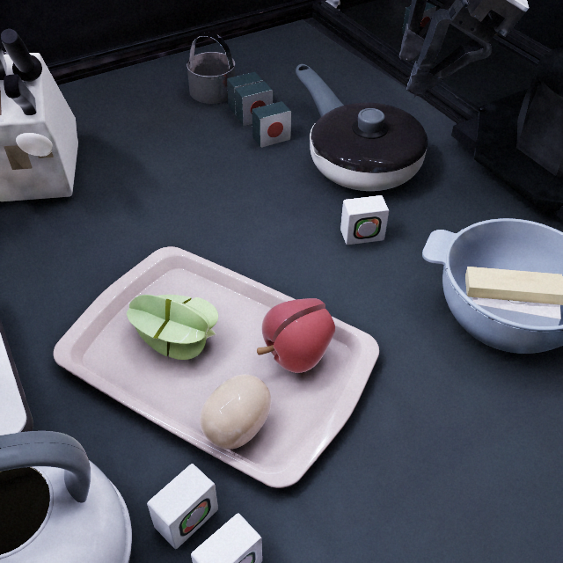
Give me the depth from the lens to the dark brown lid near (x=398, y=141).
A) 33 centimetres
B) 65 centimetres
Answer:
B
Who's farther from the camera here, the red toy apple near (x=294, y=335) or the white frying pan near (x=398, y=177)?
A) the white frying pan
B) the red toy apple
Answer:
A
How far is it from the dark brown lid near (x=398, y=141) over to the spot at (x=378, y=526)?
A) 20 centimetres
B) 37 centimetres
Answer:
B
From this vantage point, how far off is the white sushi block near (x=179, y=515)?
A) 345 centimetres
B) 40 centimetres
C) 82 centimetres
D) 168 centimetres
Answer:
B
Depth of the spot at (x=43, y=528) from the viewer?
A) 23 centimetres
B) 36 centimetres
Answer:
B
